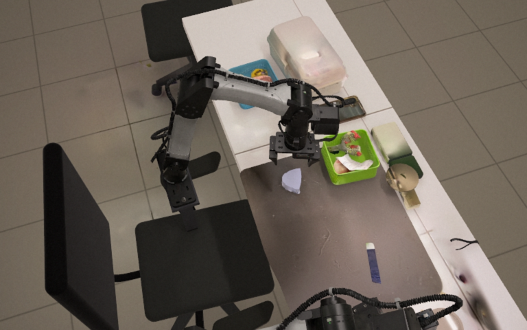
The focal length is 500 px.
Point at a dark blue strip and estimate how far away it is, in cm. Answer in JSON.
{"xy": [376, 273], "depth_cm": 131.9}
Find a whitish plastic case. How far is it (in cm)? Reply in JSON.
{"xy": [295, 42], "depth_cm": 159.5}
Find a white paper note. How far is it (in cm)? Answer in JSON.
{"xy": [367, 163], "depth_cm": 145.5}
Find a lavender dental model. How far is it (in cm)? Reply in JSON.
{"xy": [291, 177], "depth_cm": 144.5}
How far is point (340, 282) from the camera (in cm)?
131.0
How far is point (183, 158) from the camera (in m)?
1.33
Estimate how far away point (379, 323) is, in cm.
73.2
